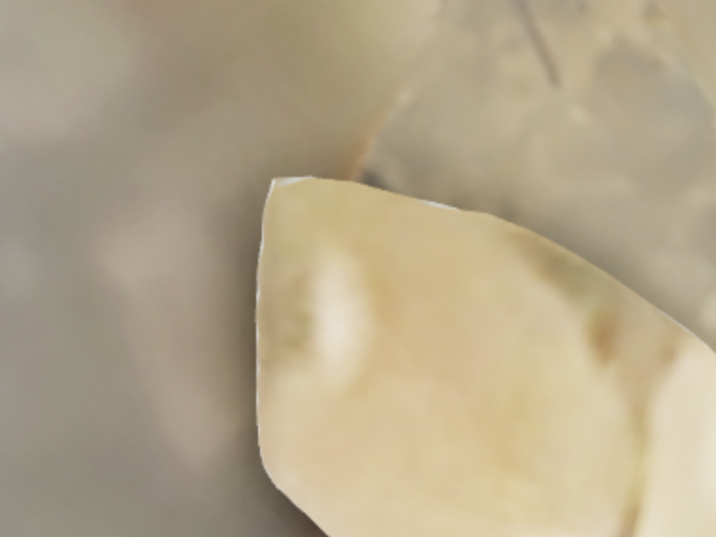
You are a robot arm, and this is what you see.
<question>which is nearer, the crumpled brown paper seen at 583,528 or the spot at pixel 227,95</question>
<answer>the crumpled brown paper seen at 583,528</answer>
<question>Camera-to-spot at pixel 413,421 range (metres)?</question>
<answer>around 0.173m</answer>
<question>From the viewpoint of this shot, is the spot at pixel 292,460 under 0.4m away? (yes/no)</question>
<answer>yes</answer>
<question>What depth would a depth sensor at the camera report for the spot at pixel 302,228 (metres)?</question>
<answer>around 0.180m</answer>
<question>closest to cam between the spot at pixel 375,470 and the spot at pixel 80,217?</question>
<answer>the spot at pixel 375,470</answer>
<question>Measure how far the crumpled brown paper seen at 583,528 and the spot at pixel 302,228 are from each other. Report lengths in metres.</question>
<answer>around 0.046m</answer>
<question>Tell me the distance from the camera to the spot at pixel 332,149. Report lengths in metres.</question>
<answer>around 0.210m</answer>
